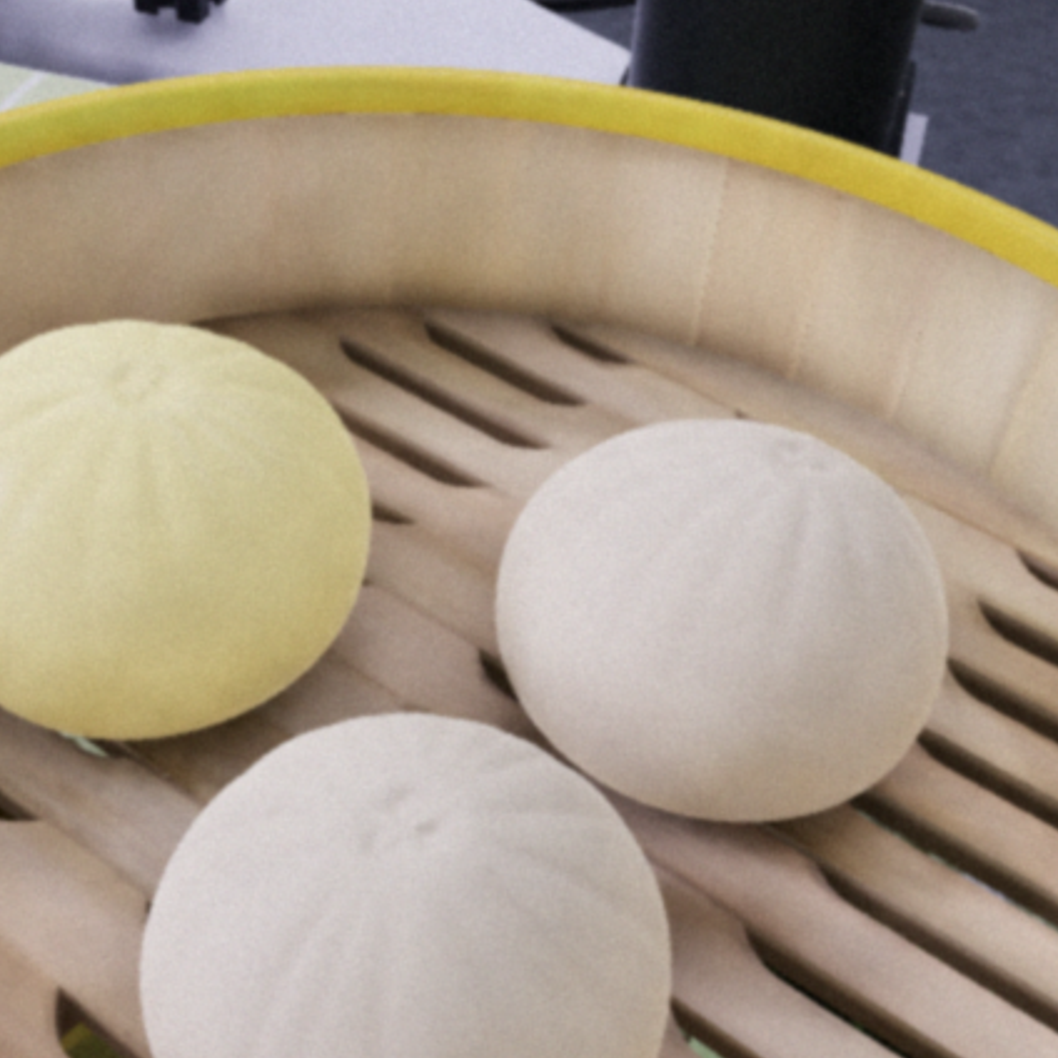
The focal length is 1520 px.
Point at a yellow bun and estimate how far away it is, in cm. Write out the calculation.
Location: (78, 510)
Edge pixels: (140, 322), (140, 737)
Span in the image = 737 - 322 = 415 px
Physical span ≈ 4.9 cm
Depth = focal length × physical span / span in the image = 1520 × 4.9 / 415 = 17.9 cm
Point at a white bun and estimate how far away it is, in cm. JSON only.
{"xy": [462, 951], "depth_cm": 12.7}
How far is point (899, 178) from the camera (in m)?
0.21
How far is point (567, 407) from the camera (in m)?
0.24
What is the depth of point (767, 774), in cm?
16.6
